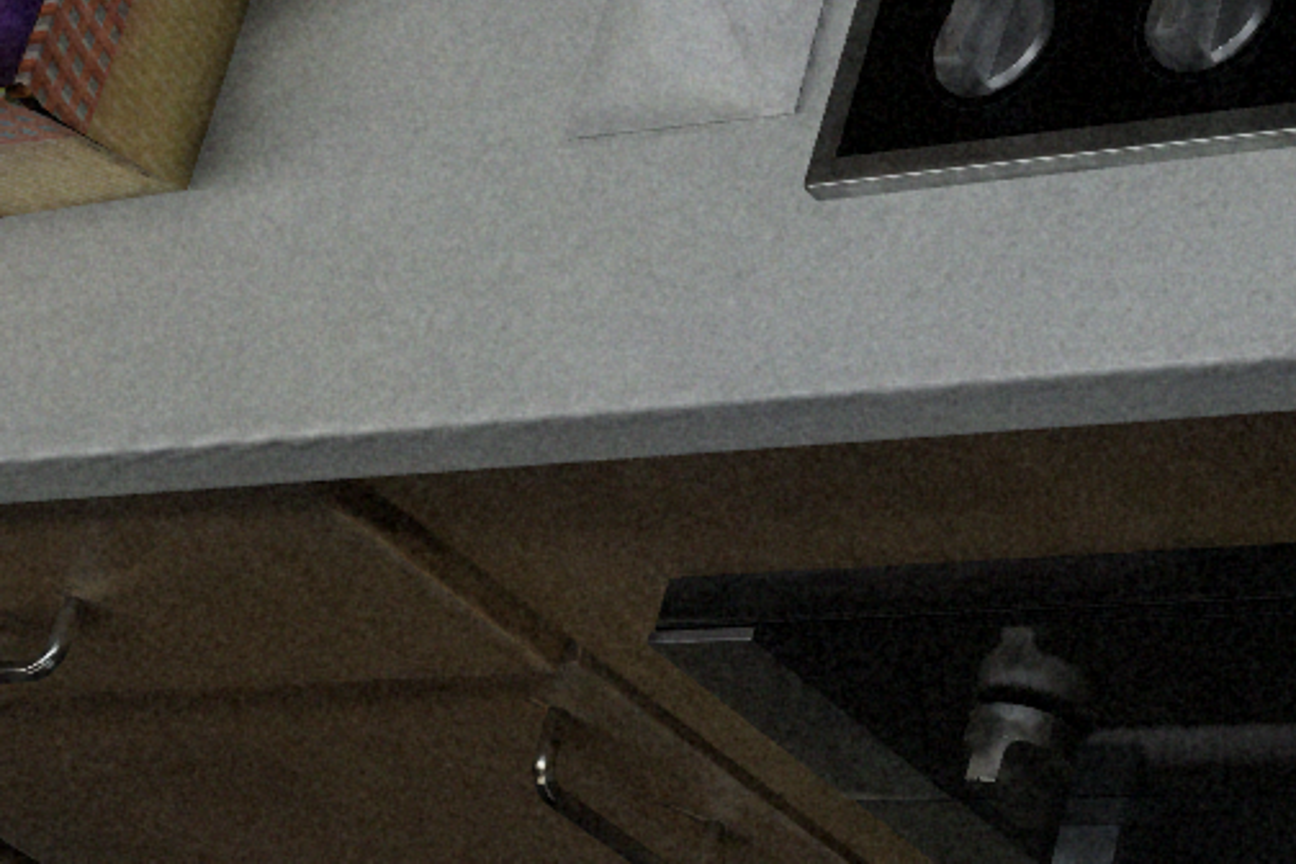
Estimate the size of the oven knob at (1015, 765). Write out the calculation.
True size ≈ 4.0 cm
Endpoints: (1002, 814), (1033, 700)
Size in the image = √((1033 - 1002)² + (814 - 700)²) = 118 px
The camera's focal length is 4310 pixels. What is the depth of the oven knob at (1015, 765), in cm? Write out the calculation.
Distance = focal length · true size / size in the image = 4310 · 4.0 / 118 = 146.1 cm
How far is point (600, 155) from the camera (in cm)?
136.2
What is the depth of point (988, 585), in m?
1.366
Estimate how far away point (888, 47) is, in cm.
129.9
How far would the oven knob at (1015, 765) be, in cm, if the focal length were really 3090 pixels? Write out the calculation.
Distance = focal length · true size / size in the image = 3090 · 4.0 / 118 = 104.7 cm
